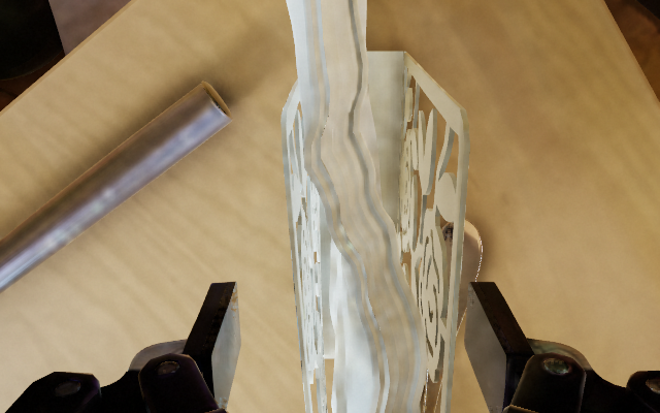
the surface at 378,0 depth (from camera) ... 24.7 cm
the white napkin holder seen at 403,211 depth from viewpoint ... 23.8 cm
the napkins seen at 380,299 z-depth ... 11.1 cm
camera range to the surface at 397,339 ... 11.4 cm
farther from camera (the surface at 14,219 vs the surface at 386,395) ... The surface at 14,219
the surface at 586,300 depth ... 29.3 cm
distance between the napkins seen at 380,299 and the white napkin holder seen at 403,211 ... 13.0 cm
